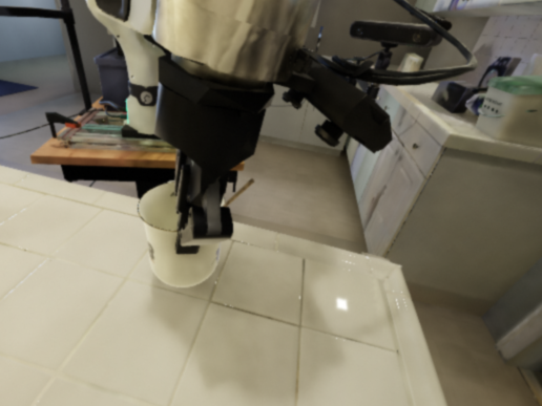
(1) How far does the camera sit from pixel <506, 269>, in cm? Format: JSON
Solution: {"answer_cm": 138.6}
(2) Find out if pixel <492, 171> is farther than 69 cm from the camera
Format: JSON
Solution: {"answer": true}
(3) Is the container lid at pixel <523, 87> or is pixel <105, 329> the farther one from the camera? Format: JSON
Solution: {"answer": "container lid at pixel <523, 87>"}
